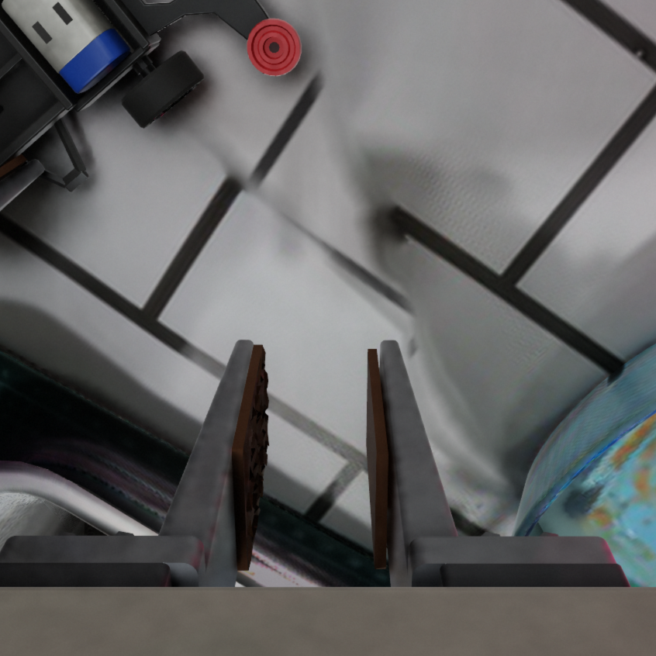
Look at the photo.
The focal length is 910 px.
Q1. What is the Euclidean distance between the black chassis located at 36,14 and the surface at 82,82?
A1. 0.018 m

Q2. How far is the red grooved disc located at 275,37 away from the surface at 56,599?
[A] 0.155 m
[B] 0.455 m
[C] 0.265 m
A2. [A] 0.155 m

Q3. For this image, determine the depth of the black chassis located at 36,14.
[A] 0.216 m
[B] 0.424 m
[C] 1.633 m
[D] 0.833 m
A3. [A] 0.216 m

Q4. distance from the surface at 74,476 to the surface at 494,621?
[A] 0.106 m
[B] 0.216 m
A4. [B] 0.216 m

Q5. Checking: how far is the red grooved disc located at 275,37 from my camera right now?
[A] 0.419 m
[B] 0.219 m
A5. [B] 0.219 m

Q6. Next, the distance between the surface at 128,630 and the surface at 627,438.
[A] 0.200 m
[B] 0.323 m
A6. [A] 0.200 m

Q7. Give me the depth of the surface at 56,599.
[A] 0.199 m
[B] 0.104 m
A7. [B] 0.104 m

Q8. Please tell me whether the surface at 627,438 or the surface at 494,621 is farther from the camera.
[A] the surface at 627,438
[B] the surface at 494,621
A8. [A] the surface at 627,438

